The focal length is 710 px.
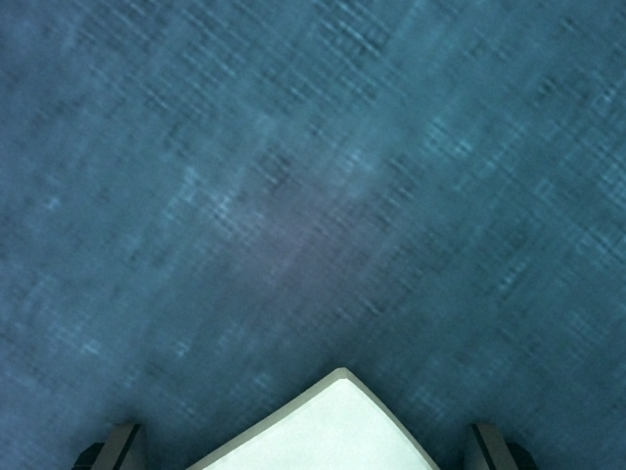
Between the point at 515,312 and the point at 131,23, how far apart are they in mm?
117

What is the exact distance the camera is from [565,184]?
0.17m

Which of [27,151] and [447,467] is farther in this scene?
[447,467]

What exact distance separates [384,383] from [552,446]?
0.05 meters

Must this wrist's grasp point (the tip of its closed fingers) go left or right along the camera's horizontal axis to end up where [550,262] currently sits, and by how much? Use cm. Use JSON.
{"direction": "right", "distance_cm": 6.1}

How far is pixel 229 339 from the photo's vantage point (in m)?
0.18

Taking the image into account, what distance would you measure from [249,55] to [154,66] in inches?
0.88

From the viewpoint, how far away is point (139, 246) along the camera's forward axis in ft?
0.58

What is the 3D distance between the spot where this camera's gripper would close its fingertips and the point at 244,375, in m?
0.03

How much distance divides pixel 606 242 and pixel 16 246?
0.15 m

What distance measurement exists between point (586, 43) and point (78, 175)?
0.12 metres

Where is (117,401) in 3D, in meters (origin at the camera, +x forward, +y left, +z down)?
(0.187, 0.051, 0.044)

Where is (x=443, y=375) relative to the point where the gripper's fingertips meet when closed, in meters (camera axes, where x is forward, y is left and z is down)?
(-0.011, -0.036, -0.021)

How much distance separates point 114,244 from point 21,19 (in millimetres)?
56

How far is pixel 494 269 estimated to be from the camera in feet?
0.58

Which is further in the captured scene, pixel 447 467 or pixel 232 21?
pixel 447 467

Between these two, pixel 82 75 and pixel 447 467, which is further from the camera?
pixel 447 467

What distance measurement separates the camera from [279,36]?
16.3cm

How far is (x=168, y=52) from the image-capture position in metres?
0.16

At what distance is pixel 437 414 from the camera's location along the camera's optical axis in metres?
0.19

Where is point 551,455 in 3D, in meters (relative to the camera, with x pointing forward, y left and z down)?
(0.192, -0.064, 0.059)

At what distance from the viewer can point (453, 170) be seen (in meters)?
0.17

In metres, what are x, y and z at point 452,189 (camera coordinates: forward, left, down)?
(0.173, -0.034, -0.011)

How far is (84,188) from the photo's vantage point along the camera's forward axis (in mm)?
172
